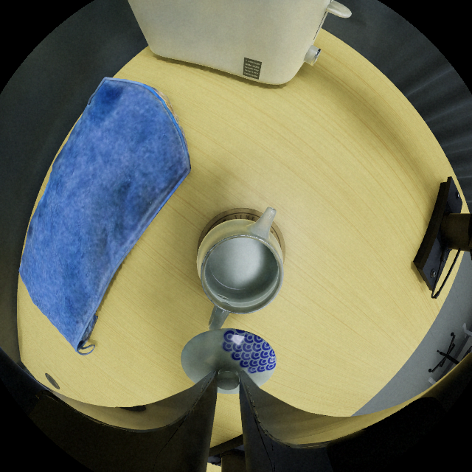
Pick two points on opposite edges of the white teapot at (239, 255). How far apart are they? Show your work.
Real size ~ 8.3 cm
Opposite edges: (233, 219), (250, 313)
Size in the image = sqrt((250 - 233)**2 + (313 - 219)**2) = 96 px
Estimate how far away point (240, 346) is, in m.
0.10
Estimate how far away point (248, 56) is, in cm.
14.0
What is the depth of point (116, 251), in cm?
19.4
